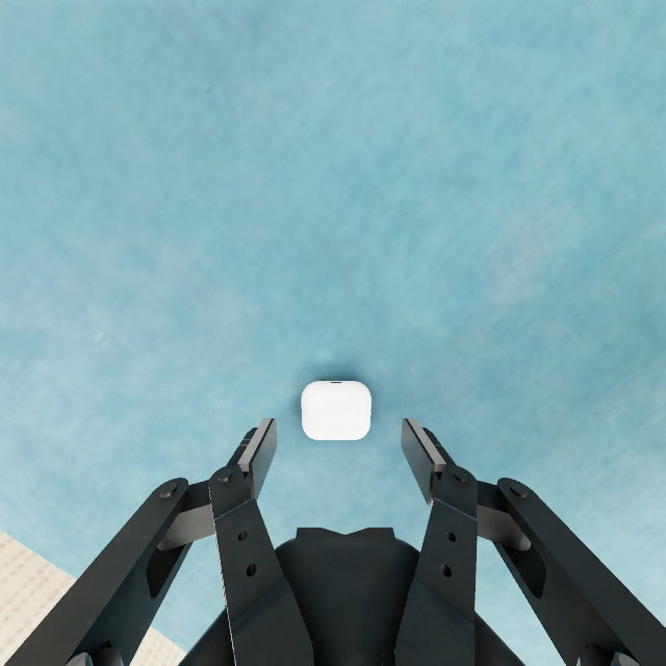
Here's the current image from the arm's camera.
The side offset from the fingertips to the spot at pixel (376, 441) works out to 34 mm to the right.
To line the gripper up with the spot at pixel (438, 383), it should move 83 mm to the right and 14 mm up.
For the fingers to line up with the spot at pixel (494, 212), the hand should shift 111 mm to the right.
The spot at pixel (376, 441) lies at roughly 175 mm from the camera.
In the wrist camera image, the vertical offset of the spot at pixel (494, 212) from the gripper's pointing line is 142 mm up.
